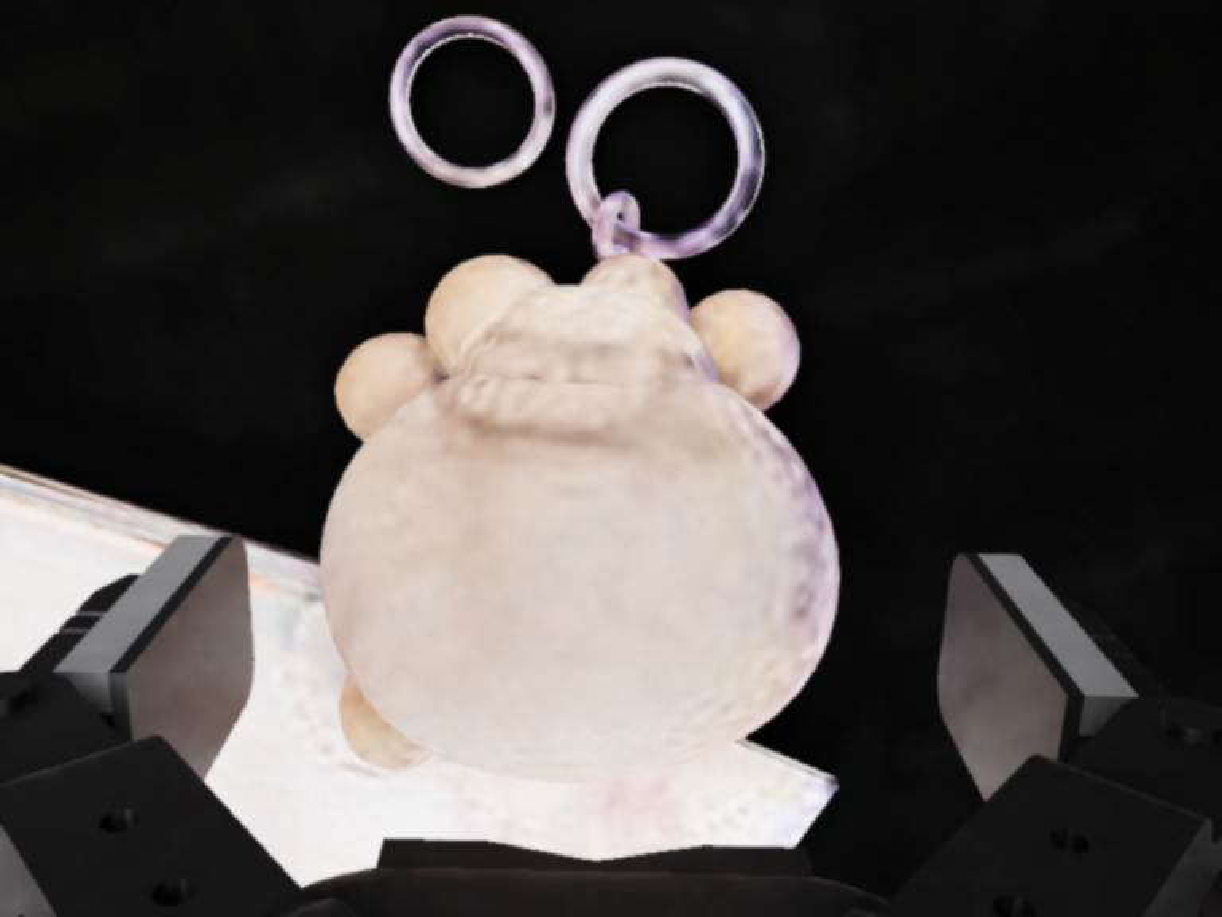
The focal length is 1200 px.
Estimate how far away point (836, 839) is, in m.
0.211
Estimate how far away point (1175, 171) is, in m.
0.176
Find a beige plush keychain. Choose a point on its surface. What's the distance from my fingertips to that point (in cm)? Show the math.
Where the fingertips would meet: pixel (598, 596), depth ~ 15.3 cm
Beige plush keychain: pixel (519, 542), depth ~ 14.2 cm
Forward = object depth - fingertip depth = 14.2 - 15.3 = -1.1 cm
Right of the fingertips ~ -0.9 cm
Down from the fingertips ~ -0.8 cm
Distance = sqrt(forward**2 + right**2 + down**2) = sqrt((-1.1)**2 + (-0.9)**2 + (-0.8)**2) = 1.6 cm
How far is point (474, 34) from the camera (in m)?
0.164
